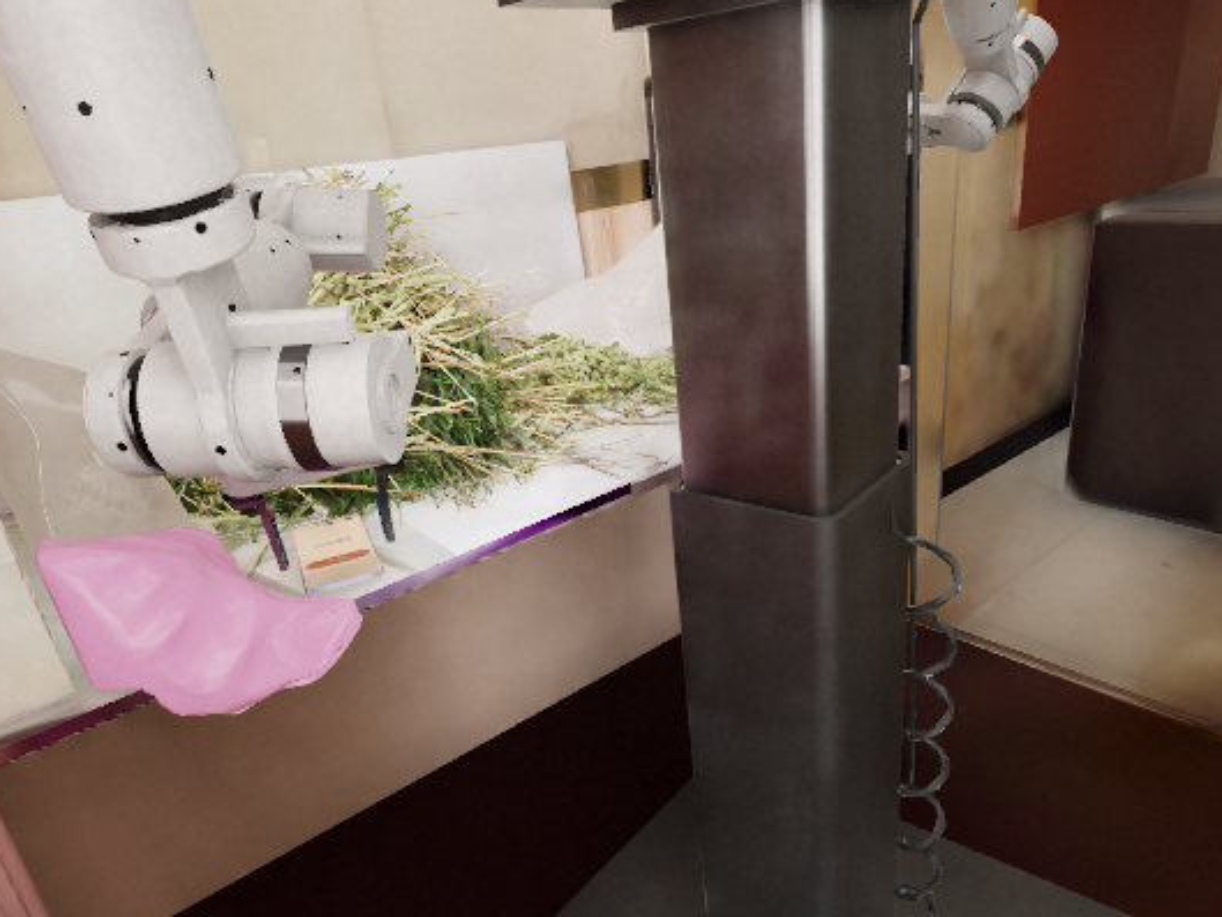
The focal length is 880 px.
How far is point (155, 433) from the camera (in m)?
0.415
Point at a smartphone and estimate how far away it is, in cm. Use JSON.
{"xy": [317, 550], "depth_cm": 90.6}
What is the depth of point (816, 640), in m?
0.612
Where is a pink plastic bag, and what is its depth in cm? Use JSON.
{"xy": [181, 640], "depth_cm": 72.5}
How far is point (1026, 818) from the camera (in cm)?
145.1
